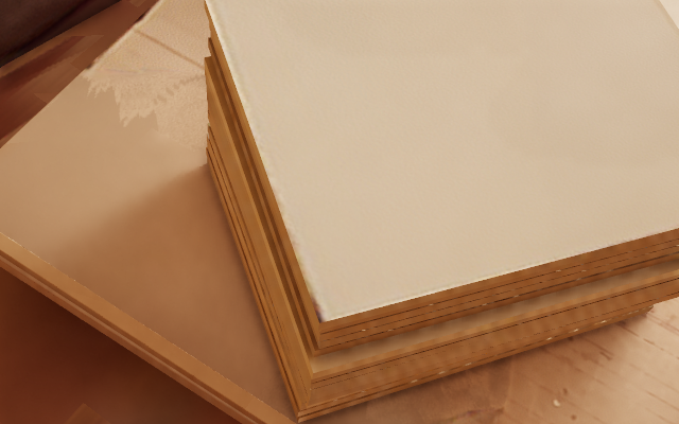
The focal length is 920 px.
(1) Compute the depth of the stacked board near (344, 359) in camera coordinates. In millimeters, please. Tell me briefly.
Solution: Close to 554 millimetres.
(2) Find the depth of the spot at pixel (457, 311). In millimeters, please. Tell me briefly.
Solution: Looks like 568 millimetres.
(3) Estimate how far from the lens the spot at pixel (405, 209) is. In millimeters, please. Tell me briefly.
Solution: 553 millimetres or so.
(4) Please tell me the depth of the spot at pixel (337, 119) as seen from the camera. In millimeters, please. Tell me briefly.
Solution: About 583 millimetres from the camera.
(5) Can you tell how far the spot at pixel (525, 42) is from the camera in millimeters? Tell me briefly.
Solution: Roughly 636 millimetres.
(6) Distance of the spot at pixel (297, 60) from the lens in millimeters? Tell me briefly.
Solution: The depth is 604 millimetres.
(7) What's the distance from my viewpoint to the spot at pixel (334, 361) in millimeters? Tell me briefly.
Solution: Estimated at 553 millimetres.
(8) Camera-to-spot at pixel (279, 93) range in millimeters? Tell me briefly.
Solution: Maybe 588 millimetres.
